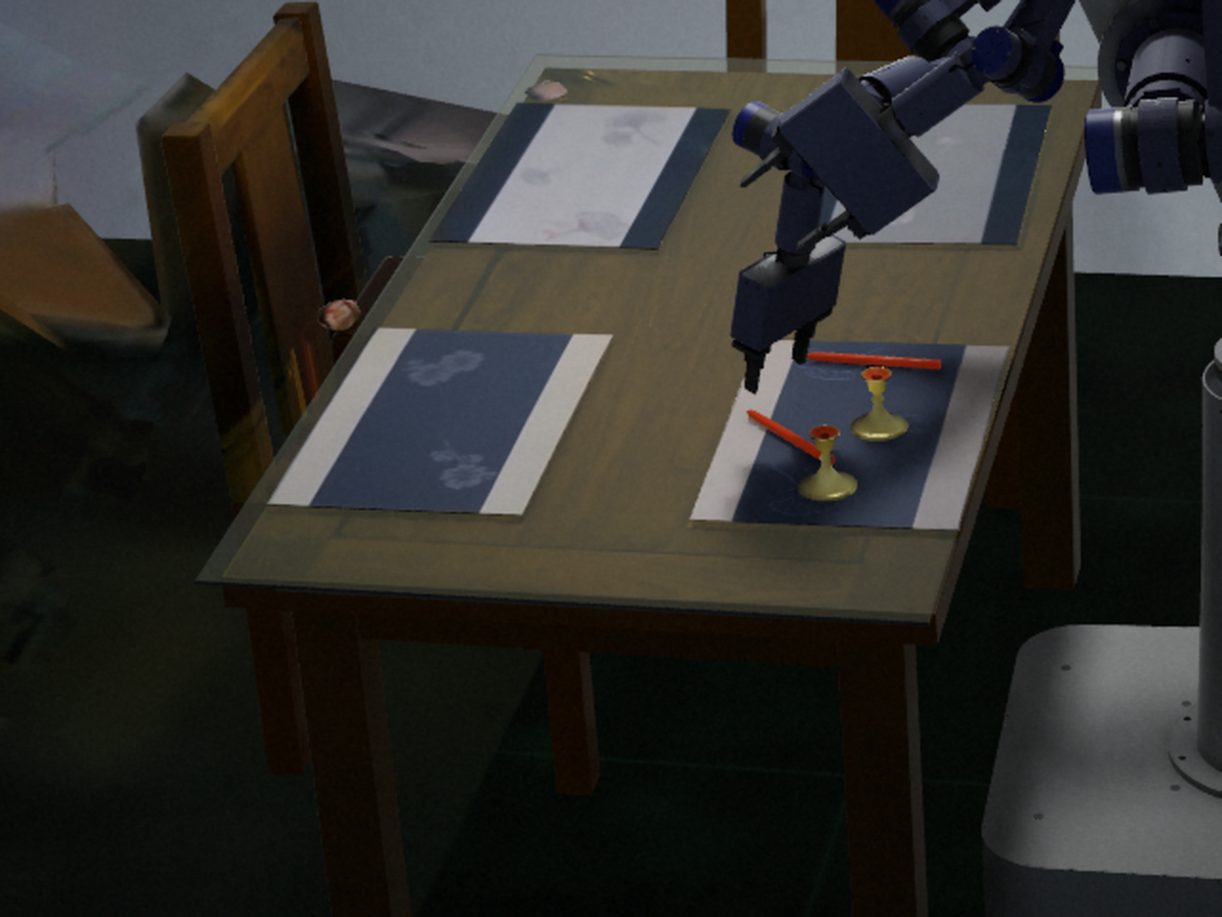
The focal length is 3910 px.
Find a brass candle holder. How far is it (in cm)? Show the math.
Pixel: (823, 440)
Edge pixels: (827, 426), (827, 500)
Apparent size = 500 - 426 = 74 px
True size ≈ 8.3 cm
Depth = focal length × true size / apparent size = 3910 × 8.3 / 74 = 438.6 cm
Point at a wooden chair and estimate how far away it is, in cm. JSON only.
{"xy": [230, 115], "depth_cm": 508.6}
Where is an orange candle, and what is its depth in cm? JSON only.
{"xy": [894, 360], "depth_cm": 465.8}
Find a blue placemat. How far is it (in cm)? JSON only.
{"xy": [447, 398], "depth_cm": 468.3}
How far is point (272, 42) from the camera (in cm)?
526.0
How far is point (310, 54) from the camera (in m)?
5.370
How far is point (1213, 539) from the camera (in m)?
4.481
